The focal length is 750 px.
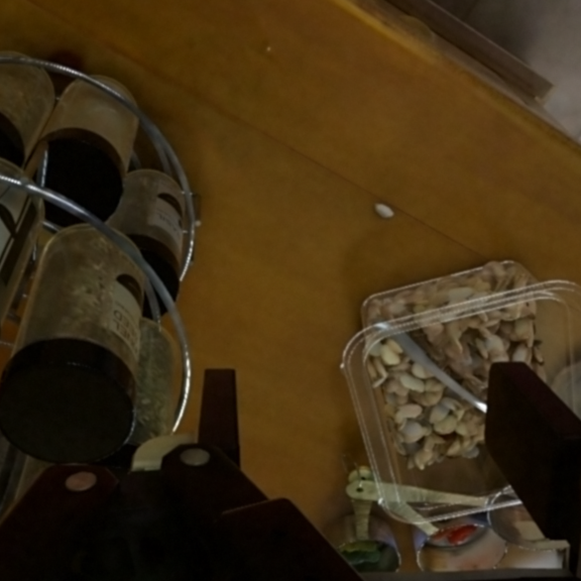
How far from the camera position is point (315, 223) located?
1.539 ft

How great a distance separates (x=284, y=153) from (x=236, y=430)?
325mm

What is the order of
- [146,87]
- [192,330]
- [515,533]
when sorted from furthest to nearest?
[515,533], [192,330], [146,87]

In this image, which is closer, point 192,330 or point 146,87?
point 146,87

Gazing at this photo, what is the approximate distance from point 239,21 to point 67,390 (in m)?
0.249

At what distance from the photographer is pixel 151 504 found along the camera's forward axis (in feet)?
0.377

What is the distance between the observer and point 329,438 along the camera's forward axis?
22.45 inches

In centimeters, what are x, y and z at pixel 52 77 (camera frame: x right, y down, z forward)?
(-13.1, -11.7, 40.6)

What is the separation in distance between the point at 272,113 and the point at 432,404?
0.217m

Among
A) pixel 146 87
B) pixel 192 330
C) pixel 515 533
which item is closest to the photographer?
pixel 146 87

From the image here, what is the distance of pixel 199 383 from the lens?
0.531m

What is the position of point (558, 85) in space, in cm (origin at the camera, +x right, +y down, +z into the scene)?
(46.1, -35.3, 135.5)

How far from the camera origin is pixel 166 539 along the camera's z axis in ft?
0.382

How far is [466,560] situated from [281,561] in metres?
0.599

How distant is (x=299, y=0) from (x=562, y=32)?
1050mm

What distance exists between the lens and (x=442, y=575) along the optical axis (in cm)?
9.9

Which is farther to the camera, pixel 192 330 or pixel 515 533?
pixel 515 533

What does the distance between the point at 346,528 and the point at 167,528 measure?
517 mm

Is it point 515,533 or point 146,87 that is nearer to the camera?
point 146,87

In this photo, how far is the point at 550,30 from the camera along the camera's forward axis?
1.302 m

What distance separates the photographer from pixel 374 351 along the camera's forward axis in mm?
465

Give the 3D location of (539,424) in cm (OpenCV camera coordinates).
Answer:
(4.6, 2.5, 14.4)

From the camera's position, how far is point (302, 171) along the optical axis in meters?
0.449
